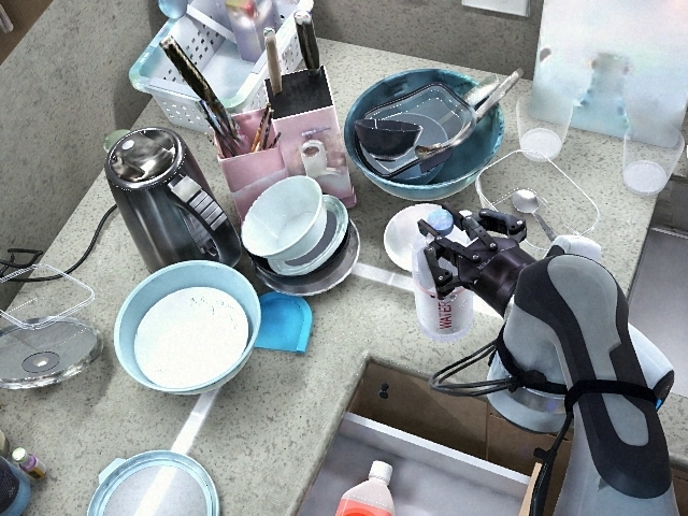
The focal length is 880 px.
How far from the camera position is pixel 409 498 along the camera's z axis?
52.34 inches

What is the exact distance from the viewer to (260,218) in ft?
4.616

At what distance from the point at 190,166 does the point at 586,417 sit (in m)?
0.783

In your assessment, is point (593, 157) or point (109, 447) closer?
point (109, 447)

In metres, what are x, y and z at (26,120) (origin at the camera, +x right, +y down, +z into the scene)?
(-0.501, -0.216, 1.382)

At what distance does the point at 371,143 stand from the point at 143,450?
1.896ft

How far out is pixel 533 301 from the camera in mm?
777

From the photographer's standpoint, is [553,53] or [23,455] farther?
[553,53]

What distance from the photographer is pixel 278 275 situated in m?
1.336

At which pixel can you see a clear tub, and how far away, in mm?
(47,295), 1460 mm

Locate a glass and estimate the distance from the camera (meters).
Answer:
(533, 119), 1.504 meters

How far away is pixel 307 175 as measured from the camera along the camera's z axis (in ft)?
4.620

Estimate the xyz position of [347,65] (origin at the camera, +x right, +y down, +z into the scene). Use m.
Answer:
(0.007, -0.369, 1.675)

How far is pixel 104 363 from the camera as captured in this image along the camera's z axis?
1.378 metres

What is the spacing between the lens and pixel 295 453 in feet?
4.128

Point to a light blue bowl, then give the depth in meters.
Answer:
[143, 292], 1.340 meters

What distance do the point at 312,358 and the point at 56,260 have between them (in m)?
0.496

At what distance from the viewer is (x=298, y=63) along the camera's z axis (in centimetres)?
169.1

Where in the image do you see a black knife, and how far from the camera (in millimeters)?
(201, 89), 1364 millimeters

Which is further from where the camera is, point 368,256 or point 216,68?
point 216,68

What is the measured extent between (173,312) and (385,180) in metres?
0.390
